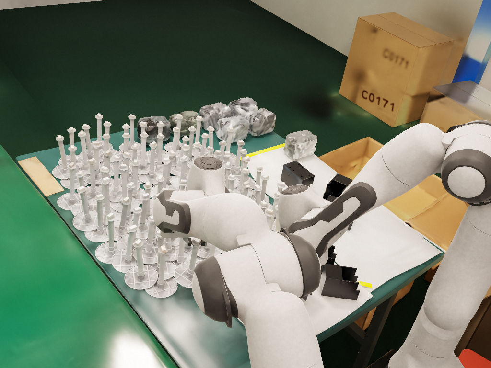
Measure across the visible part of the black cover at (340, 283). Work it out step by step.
Actual span ≈ 9.6 cm
Edge pixels: (338, 298), (343, 266)
Span in the image = √((343 − 338)² + (298 − 266)²) = 32 px
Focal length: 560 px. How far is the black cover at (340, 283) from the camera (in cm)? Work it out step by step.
Distance from the camera = focal length × actual span ÷ span in the image = 560 × 9.6 ÷ 32 = 168.0 cm
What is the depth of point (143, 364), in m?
1.394
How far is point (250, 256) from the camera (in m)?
0.913
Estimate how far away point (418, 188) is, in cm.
251.9
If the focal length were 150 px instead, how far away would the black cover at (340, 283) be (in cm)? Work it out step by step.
Distance from the camera = focal length × actual span ÷ span in the image = 150 × 9.6 ÷ 32 = 45.0 cm
